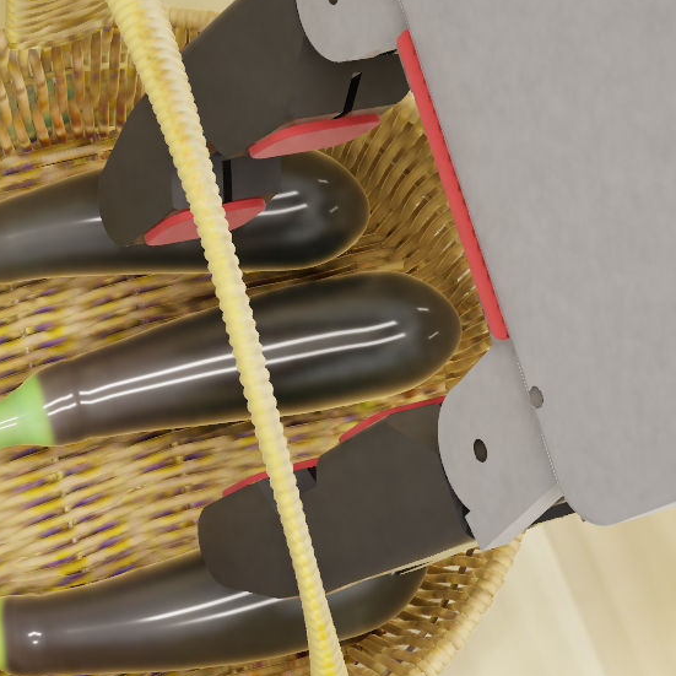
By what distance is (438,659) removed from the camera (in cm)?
69.4

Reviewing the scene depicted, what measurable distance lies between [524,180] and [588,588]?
1.024 ft

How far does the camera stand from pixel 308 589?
50.9 centimetres

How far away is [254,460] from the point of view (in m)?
0.774

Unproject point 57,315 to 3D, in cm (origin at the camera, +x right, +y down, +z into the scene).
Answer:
(-9.7, -0.8, 77.5)

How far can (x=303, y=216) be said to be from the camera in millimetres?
747

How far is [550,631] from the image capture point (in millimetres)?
786

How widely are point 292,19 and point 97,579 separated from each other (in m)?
0.255

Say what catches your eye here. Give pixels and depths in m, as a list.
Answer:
- dark eggplant (104, 618): 0.721 m

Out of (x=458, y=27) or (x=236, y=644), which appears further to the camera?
(x=236, y=644)

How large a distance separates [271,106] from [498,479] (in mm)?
124

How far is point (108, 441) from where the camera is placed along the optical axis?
0.770m

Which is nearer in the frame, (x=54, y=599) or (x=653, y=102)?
(x=653, y=102)

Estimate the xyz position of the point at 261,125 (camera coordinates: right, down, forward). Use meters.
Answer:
(-0.020, -0.057, 0.604)

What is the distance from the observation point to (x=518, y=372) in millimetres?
526

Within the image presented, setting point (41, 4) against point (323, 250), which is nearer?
point (41, 4)

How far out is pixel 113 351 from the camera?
74.3 centimetres

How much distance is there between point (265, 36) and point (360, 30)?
0.045 meters
